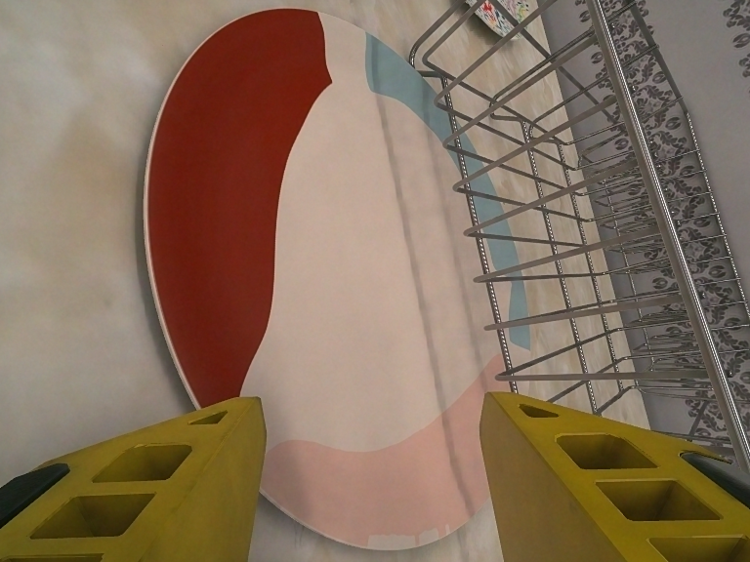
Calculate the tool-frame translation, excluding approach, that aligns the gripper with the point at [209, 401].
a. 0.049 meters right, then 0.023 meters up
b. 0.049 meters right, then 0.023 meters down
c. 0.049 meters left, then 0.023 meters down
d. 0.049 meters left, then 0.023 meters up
c. 0.049 meters left, then 0.023 meters down
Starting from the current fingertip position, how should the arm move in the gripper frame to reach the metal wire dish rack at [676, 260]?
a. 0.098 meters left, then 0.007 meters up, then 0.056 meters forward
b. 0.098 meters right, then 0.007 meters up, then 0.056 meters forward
b. 0.098 meters right, then 0.007 meters up, then 0.056 meters forward
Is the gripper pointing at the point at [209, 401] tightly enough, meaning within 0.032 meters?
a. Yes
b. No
b. No
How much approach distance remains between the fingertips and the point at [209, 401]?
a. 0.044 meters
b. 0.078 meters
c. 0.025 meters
c. 0.025 meters
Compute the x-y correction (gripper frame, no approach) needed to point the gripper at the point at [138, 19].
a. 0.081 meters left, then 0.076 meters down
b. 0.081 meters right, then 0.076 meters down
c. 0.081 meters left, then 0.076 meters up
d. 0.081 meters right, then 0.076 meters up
c. 0.081 meters left, then 0.076 meters up
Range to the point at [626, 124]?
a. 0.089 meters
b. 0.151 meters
b. 0.151 meters
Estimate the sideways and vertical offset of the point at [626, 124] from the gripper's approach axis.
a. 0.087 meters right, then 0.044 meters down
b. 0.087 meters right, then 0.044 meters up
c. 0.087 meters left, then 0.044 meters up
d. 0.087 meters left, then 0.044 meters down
b. 0.087 meters right, then 0.044 meters up
